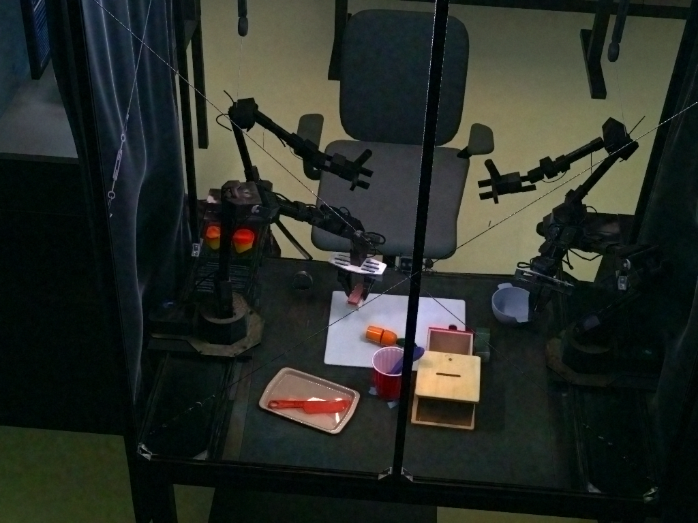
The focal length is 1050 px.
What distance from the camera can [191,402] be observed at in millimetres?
2585

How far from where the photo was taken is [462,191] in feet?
11.766

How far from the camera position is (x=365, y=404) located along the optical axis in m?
2.600

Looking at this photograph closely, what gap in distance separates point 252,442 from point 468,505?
0.531 metres

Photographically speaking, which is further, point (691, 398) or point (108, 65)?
point (691, 398)

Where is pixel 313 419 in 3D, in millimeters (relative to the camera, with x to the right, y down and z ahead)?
(-87, 383, 2554)

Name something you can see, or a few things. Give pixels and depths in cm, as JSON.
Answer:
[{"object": "blue grey bowl", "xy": [506, 296], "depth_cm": 288.2}, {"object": "rectangular tray", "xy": [292, 385], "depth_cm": 263.4}, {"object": "round metal cookie cutter", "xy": [302, 295], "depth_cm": 287.1}, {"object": "toy knife", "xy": [322, 409], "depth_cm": 257.3}, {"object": "wooden box", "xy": [448, 358], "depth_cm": 257.7}]

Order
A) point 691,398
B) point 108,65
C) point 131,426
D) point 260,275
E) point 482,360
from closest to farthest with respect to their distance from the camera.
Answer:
point 108,65 < point 691,398 < point 131,426 < point 482,360 < point 260,275

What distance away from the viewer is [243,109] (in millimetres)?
2888

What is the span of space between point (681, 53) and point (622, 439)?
36.67 inches

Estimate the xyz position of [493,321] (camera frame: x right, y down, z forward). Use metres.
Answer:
(0.391, 0.161, 2.841)

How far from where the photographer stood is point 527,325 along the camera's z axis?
2.833m

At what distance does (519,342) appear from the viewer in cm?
278.3

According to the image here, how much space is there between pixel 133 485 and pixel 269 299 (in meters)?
0.637

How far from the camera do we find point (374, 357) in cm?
257.5

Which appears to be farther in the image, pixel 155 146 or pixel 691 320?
pixel 155 146

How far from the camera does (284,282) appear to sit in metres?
2.928

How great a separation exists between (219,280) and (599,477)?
3.363 ft
